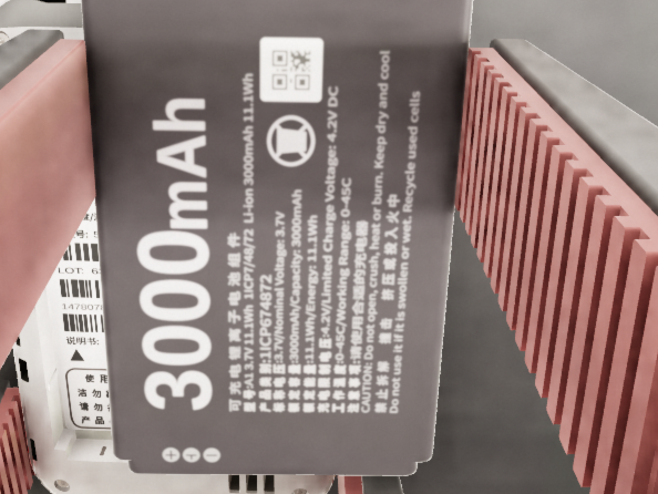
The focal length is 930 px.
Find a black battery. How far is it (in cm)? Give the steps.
Pixel: (228, 316)
Endpoints: (95, 210), (453, 214)
Apparent size = √((453 − 95)² + (214 − 210)²) = 358 px
True size ≈ 4.8 cm
Depth = focal length × true size ÷ apparent size = 930 × 4.8 ÷ 358 = 12.5 cm
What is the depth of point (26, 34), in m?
0.11
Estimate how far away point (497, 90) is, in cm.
10.0
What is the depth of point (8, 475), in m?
0.18
